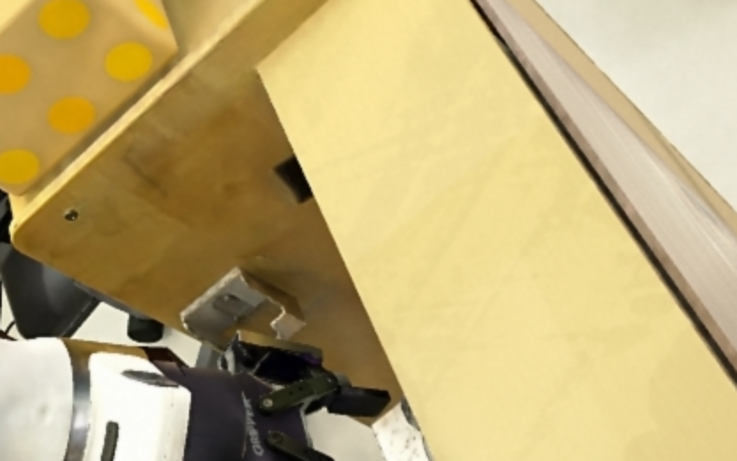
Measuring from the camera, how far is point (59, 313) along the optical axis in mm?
1756

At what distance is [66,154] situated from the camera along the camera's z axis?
3.171 ft

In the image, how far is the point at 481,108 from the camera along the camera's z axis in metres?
0.756

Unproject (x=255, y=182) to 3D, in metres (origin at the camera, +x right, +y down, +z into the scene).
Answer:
(-0.088, -0.037, 0.988)

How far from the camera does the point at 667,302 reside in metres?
0.623

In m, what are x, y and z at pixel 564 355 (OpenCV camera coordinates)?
(0.101, 0.064, 0.648)

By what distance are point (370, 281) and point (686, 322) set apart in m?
0.209

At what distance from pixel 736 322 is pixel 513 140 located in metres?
0.161

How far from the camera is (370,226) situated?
30.42 inches

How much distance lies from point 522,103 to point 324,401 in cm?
22.0

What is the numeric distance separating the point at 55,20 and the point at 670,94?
49.01 inches

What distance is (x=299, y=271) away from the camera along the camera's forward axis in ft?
3.524

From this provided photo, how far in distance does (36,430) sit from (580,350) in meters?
0.274

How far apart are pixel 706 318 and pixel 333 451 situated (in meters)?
1.471

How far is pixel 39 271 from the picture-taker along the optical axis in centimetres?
180.9

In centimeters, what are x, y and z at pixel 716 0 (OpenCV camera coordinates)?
(54.1, -35.7, 194.0)

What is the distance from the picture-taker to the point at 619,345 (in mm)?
630

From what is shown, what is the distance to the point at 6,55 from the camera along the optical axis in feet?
2.912
